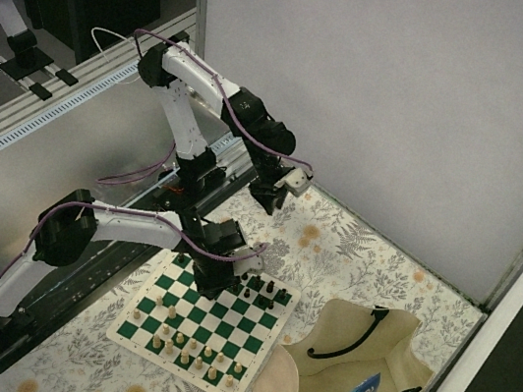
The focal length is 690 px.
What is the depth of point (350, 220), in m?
1.852
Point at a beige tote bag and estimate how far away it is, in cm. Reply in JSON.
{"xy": [294, 370], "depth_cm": 129.1}
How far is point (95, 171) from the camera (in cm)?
180.0
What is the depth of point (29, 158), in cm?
178.6
